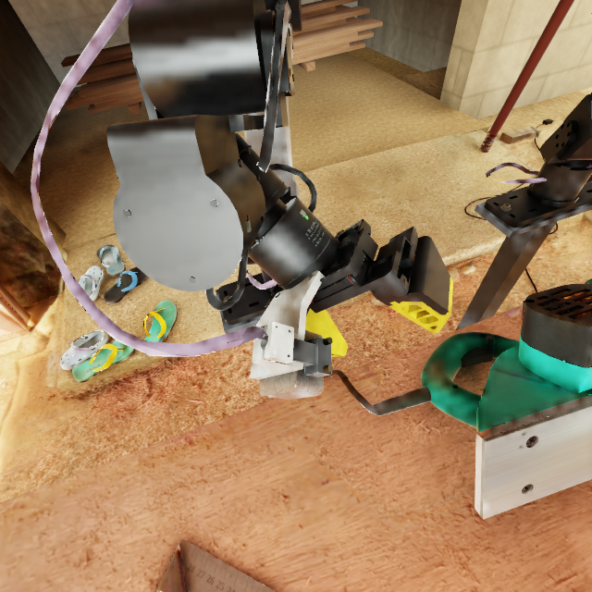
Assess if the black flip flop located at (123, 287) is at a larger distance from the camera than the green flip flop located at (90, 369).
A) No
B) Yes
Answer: B
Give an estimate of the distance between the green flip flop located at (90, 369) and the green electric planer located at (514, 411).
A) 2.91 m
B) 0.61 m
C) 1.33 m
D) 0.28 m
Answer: C
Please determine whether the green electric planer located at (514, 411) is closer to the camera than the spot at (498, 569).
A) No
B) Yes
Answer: B
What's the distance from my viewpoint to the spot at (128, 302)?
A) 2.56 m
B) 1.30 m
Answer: B
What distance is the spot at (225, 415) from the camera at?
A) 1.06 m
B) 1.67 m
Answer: A
